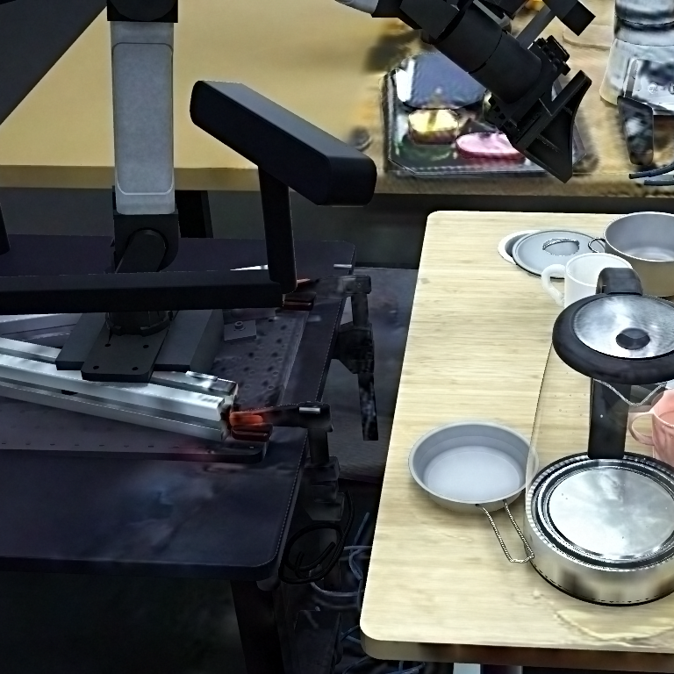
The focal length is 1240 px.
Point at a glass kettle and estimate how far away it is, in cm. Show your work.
Pixel: (648, 431)
Edge pixels: (606, 606), (634, 269)
Size in the image = √((634 - 606)² + (606 - 269)²) = 338 px
Actual size ≈ 28.2 cm
Depth = focal length × actual size / size in the image = 1240 × 28.2 / 338 = 103.5 cm
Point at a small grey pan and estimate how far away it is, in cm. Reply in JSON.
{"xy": [468, 453], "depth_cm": 121.3}
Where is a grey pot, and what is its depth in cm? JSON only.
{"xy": [656, 252], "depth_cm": 153.0}
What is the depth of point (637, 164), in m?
1.895
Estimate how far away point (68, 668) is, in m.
2.023
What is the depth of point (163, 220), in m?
1.227
